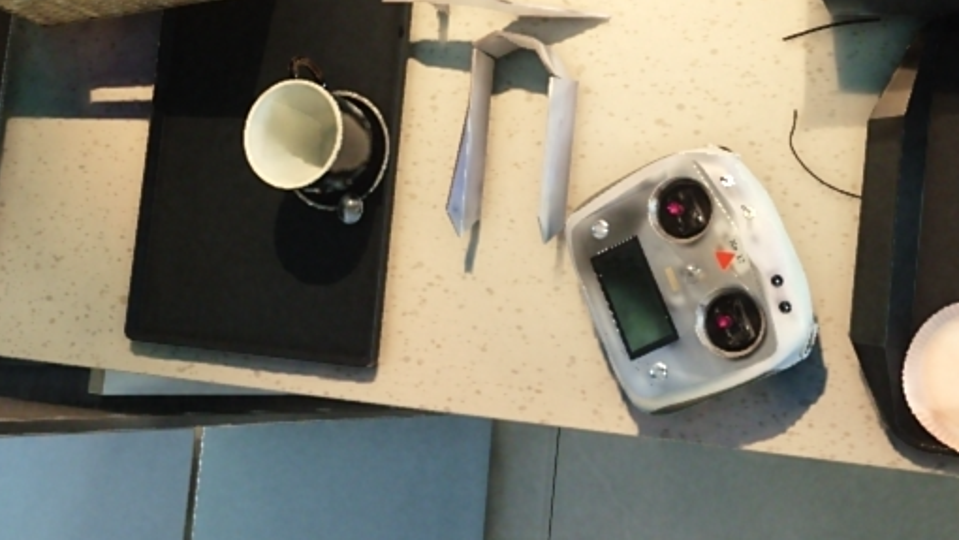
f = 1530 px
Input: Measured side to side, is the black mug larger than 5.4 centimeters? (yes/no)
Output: yes
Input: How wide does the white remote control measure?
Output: 15.8 centimeters
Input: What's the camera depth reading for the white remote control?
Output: 109.9 centimeters
